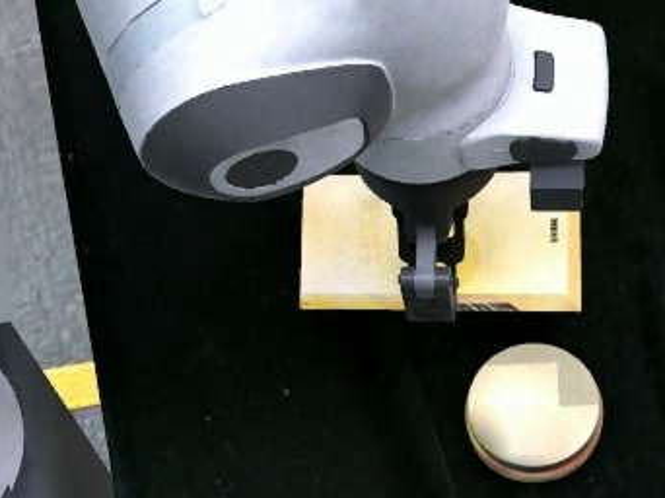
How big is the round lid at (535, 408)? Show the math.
Real span ≈ 7.2 cm
Edge pixels: (466, 408), (598, 408)
Span in pixels = 598 - 466 = 132 px
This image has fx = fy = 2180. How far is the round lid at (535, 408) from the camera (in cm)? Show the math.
Distance from the camera = focal length * real span / span in pixels = 2180 * 7.2 / 132 = 118.9 cm
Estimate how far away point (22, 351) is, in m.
1.31
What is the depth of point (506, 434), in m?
1.19
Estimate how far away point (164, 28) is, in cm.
91.1
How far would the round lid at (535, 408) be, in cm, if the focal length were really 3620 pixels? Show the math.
Distance from the camera = focal length * real span / span in pixels = 3620 * 7.2 / 132 = 197.5 cm
